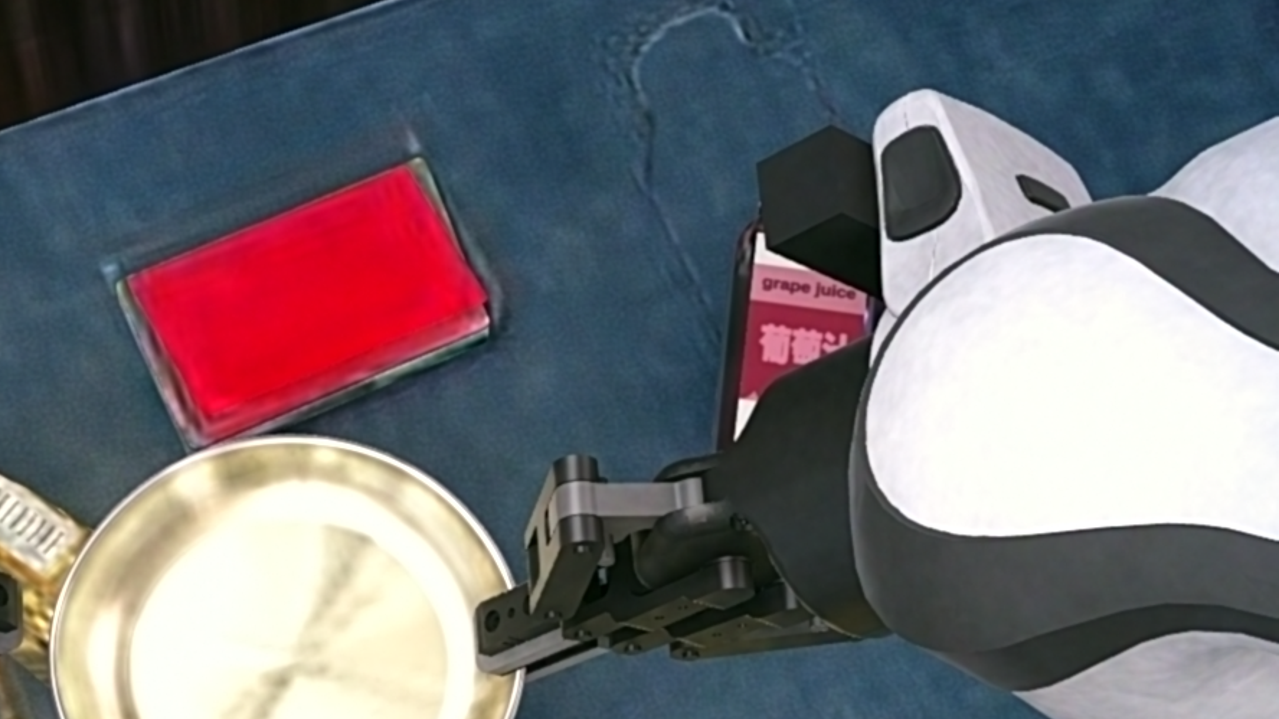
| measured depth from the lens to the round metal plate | 85.2 cm. |
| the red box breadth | 7.5 cm. |
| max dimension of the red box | 12.2 cm. |
